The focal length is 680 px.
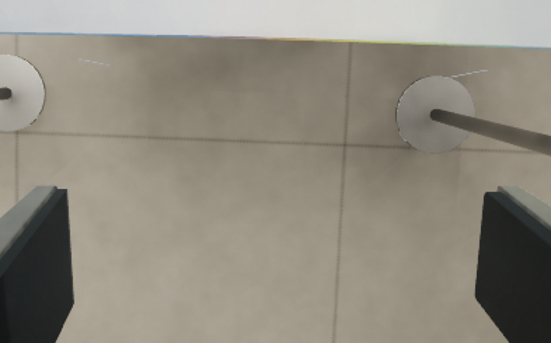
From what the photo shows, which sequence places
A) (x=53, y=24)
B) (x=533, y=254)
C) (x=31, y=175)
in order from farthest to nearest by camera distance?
(x=31, y=175) > (x=53, y=24) > (x=533, y=254)

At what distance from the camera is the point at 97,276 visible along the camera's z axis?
1.266m

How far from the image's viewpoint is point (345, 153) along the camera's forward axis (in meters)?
1.248

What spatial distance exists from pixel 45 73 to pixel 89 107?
9.9cm

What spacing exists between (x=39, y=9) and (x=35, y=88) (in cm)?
76.9

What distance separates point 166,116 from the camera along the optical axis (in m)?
1.224

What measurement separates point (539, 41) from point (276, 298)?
0.880 m

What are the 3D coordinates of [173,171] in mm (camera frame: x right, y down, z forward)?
(-188, 0, 1240)

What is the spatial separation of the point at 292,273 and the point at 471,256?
0.331m

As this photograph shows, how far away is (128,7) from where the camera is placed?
0.475m

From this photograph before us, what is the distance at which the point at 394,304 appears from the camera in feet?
4.253

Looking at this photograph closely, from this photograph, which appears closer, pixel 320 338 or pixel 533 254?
pixel 533 254

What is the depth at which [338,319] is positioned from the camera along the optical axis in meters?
1.297

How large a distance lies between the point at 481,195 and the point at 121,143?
2.176ft

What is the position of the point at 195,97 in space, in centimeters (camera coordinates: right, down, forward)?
(-14.5, -13.5, 122.0)

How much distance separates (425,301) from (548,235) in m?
1.230

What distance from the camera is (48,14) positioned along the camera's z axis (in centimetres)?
47.3

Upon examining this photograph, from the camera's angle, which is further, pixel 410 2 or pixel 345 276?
pixel 345 276

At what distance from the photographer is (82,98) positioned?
1.212 metres

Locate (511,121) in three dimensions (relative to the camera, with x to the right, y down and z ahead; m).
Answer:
(0.421, -0.091, 1.250)

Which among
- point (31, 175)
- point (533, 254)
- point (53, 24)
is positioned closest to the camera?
point (533, 254)

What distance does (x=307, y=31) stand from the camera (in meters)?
0.483
